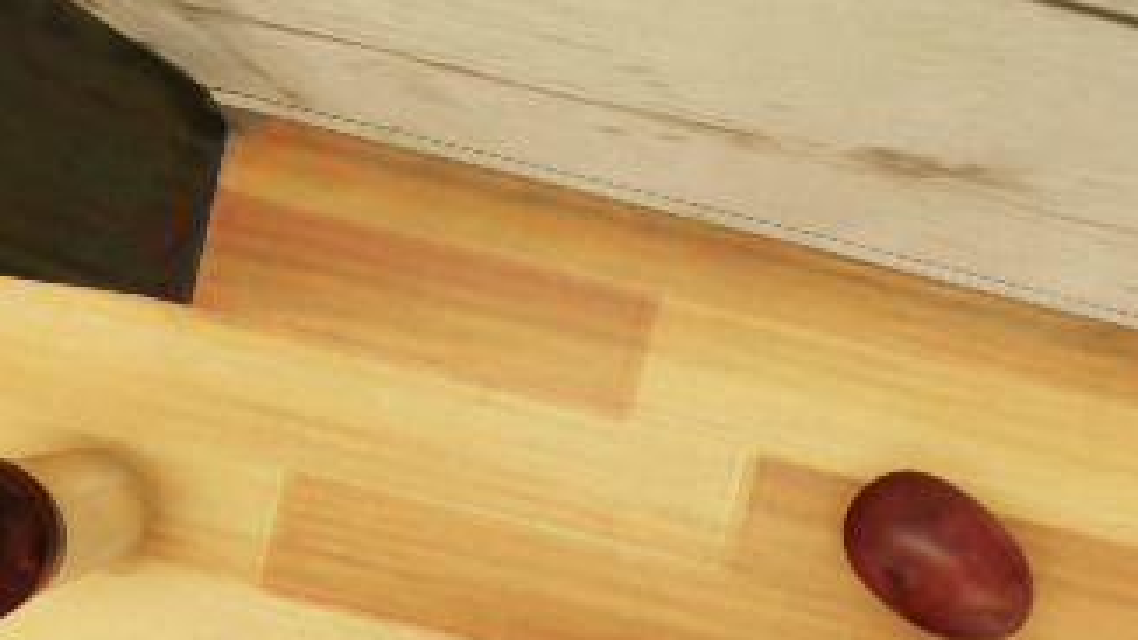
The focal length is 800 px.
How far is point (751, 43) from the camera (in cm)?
8.1
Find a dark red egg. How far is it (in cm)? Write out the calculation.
Pixel: (943, 578)
Opposite edges: (866, 486), (1015, 634)
Apparent size = sqrt((1015 - 866)^2 + (634 - 486)^2) = 210 px
Real size: about 4.6 cm
Depth = focal length * real size / apparent size = 800 * 4.6 / 210 = 17.5 cm
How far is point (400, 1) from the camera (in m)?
0.093
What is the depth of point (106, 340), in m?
0.184
